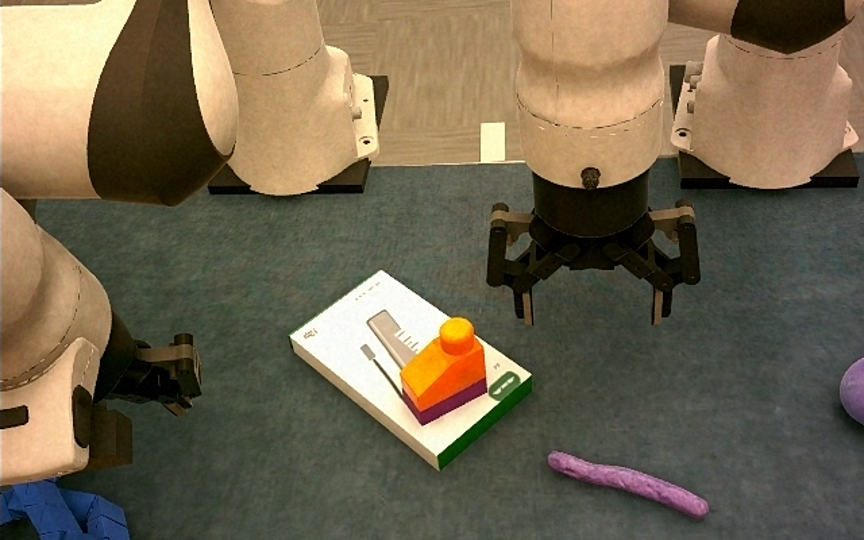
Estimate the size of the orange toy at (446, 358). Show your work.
Physical size: about 7.4 cm
Endpoints: (401, 384), (478, 341)
Apparent size = sqrt((478 - 401)^2 + (384 - 341)^2) = 88 px
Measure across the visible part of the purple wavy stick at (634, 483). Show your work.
Physical size: about 12.7 cm
Endpoints: (548, 455), (708, 508)
Apparent size = sqrt((708 - 548)^2 + (508 - 455)^2) = 169 px
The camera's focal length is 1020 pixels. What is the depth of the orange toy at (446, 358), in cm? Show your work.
Depth = focal length * physical size / apparent size = 1020 * 7.4 / 88 = 85.8 cm
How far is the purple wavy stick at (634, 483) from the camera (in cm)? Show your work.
Depth = focal length * physical size / apparent size = 1020 * 12.7 / 169 = 76.7 cm
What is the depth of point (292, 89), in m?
1.012
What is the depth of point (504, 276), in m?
0.725
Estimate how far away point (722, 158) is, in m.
1.014
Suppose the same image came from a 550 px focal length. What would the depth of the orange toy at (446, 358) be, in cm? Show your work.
Depth = focal length * physical size / apparent size = 550 * 7.4 / 88 = 46.2 cm
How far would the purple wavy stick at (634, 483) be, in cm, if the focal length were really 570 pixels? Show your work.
Depth = focal length * physical size / apparent size = 570 * 12.7 / 169 = 42.8 cm
